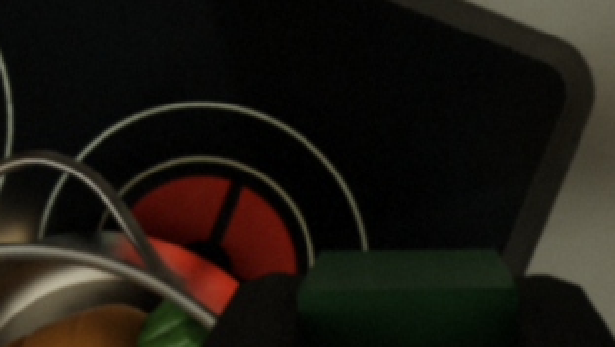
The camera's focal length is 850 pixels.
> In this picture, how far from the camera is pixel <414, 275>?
Roughly 0.151 m.
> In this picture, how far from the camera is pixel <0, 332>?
Roughly 0.248 m.
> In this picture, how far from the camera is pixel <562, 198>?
Roughly 0.230 m.
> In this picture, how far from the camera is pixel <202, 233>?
Roughly 0.239 m.
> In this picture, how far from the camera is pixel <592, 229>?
Roughly 0.230 m.
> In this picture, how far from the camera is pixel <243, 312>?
Roughly 0.142 m.
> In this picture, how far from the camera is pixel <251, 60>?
Roughly 0.232 m.
